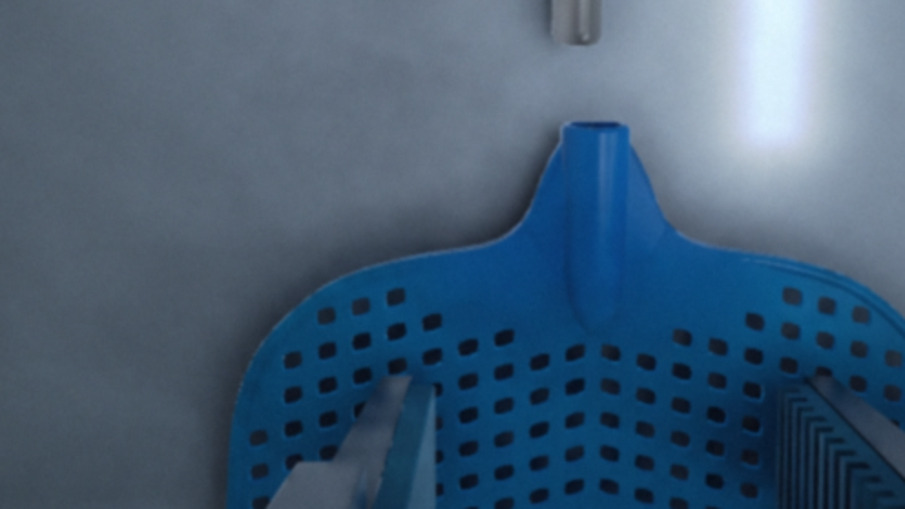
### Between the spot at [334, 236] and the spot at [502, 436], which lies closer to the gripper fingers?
That would be the spot at [502, 436].

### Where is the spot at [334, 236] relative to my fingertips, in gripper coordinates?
You'd move 3.4 cm to the left, 2.5 cm up and 0.5 cm forward.

